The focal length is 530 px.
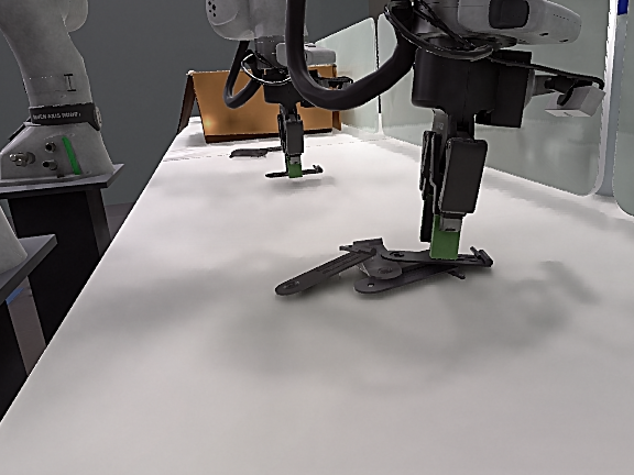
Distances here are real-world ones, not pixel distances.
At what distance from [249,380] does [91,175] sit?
879 mm

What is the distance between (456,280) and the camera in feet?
1.481

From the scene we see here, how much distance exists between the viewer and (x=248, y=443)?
27.5 cm

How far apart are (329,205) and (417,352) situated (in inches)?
17.13

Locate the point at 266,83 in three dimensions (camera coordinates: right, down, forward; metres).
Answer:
(-0.071, -0.224, 0.774)

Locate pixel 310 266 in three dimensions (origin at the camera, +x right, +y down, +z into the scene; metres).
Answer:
(-0.005, 0.029, 0.520)

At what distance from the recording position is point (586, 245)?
504 mm

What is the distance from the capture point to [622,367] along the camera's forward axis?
0.302 m

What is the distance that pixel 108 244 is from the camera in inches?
47.12

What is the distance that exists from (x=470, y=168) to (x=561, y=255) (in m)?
0.164

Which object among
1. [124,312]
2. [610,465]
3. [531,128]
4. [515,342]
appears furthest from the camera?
[531,128]

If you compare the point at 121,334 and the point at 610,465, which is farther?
the point at 121,334

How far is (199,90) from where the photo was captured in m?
1.587

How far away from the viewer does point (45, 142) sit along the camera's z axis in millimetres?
1050

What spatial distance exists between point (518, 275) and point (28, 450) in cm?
37.2

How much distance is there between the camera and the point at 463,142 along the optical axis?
38.5 cm

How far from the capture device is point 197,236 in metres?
0.658

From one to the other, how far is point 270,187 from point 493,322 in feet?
1.977

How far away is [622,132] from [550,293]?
260 millimetres

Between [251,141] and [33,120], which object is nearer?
[33,120]

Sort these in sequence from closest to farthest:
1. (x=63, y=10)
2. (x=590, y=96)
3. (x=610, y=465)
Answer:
(x=610, y=465) → (x=590, y=96) → (x=63, y=10)

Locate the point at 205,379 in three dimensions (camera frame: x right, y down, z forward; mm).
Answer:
(-70, 90, 339)

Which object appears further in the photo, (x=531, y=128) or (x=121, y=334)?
(x=531, y=128)
